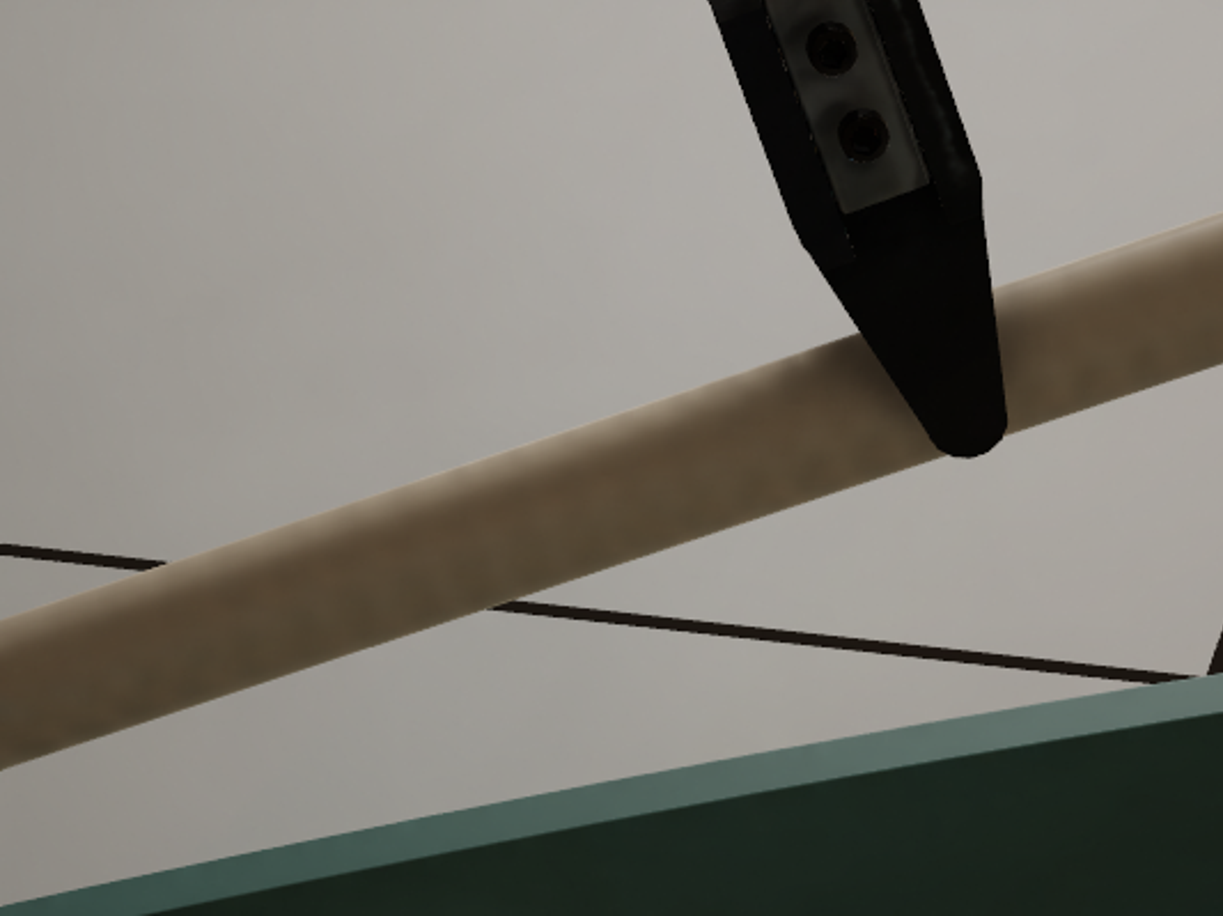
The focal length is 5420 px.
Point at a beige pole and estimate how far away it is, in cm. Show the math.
Position in the image: (737, 428)
Edge pixels: (428, 475), (473, 612)
Span in the image = sqrt((473 - 428)**2 + (612 - 475)**2) = 144 px
Physical span ~ 1.6 cm
Depth = focal length * physical span / span in the image = 5420 * 1.6 / 144 = 60.2 cm
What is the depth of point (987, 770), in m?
0.653
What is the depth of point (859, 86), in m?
0.556
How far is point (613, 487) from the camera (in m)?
0.584
